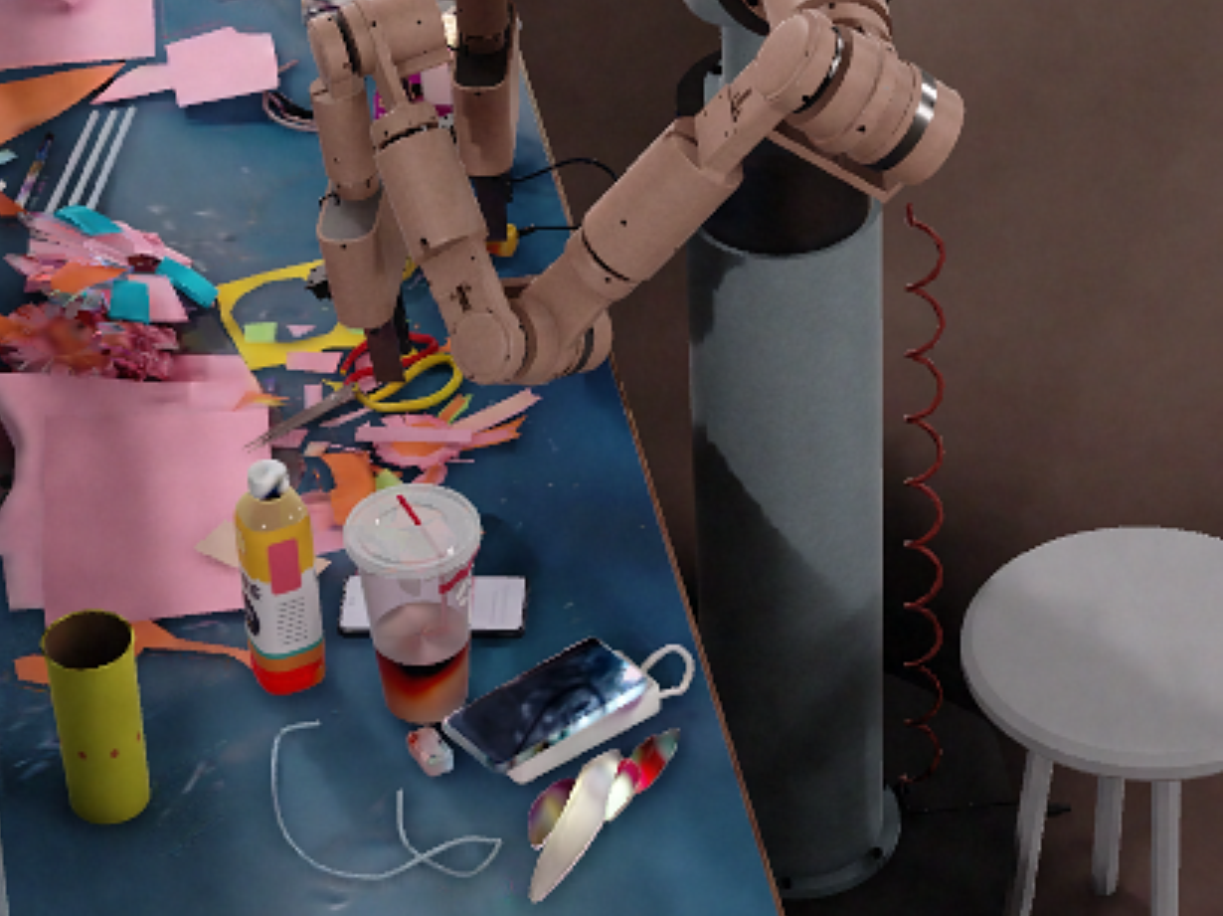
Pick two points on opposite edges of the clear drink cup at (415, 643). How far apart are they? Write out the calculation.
Actual span ≈ 7.5 cm
Endpoints: (375, 647), (468, 639)
Span in the image = √((468 - 375)² + (647 - 639)²) = 93 px
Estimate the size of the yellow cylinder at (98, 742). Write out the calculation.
Actual span ≈ 18.0 cm
Endpoints: (84, 608), (107, 823)
Span in the image = √((107 - 84)² + (823 - 608)²) = 216 px
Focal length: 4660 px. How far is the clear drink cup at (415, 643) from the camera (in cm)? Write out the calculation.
Distance from the camera = focal length · actual span / span in the image = 4660 · 7.5 / 93 = 375.8 cm
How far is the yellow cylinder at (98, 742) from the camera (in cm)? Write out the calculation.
Distance from the camera = focal length · actual span / span in the image = 4660 · 18.0 / 216 = 388.3 cm
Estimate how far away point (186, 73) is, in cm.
457.6
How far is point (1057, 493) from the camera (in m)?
5.116
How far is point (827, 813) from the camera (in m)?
4.547
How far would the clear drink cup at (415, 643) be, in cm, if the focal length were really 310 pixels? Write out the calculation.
Distance from the camera = focal length · actual span / span in the image = 310 · 7.5 / 93 = 25.0 cm
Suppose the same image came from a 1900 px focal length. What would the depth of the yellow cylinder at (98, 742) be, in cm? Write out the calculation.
Distance from the camera = focal length · actual span / span in the image = 1900 · 18.0 / 216 = 158.3 cm
